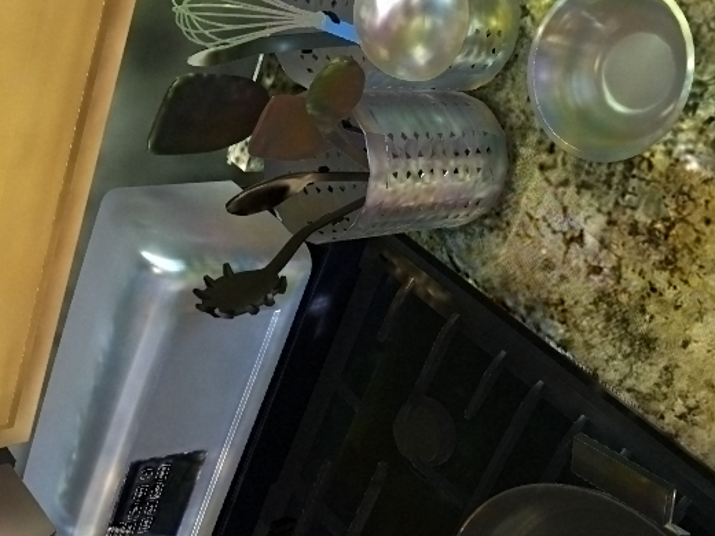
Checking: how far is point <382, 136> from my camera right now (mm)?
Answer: Point <382, 136> sits about 798 mm away.
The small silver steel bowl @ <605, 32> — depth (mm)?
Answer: Somewhere near 834 mm.
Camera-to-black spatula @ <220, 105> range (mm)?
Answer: Close to 775 mm.
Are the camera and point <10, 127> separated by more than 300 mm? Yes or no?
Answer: yes
